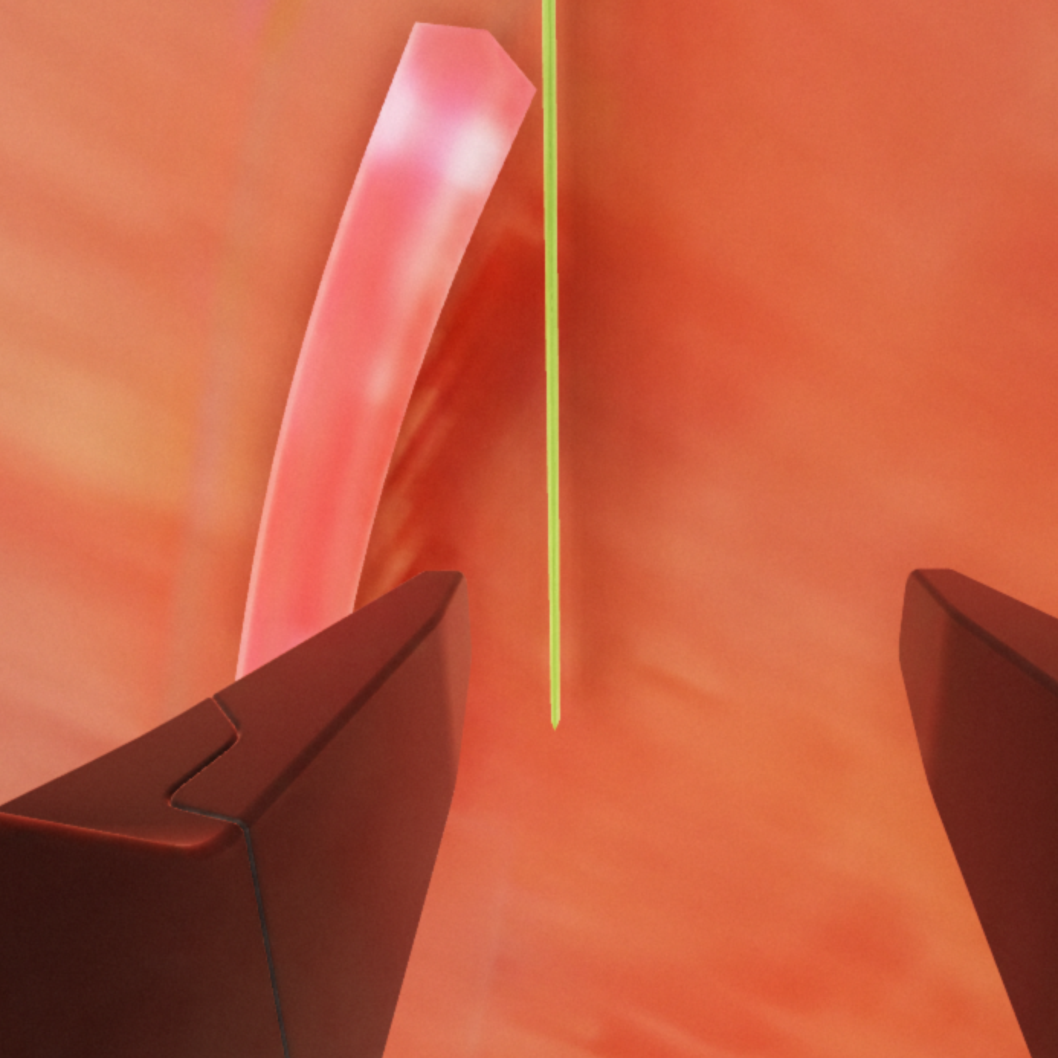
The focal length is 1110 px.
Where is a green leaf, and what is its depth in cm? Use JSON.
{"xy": [550, 240], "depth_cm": 11.4}
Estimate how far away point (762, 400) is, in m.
0.13
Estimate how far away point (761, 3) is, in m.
0.11
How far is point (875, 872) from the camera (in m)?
0.15
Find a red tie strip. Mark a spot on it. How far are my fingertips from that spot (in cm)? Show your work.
Where the fingertips would meet: pixel (685, 620), depth: about 11.2 cm
Red tie strip: pixel (405, 197), depth: about 10.6 cm
Ahead = object depth - fingertip depth = 10.6 - 11.2 = -0.6 cm
Right of the fingertips: about -2.7 cm
Down from the fingertips: about -4.1 cm
Distance = sqrt(ahead^2 + right^2 + down^2) = sqrt((-0.6)^2 + (-2.7)^2 + (-4.1)^2) = 4.9 cm
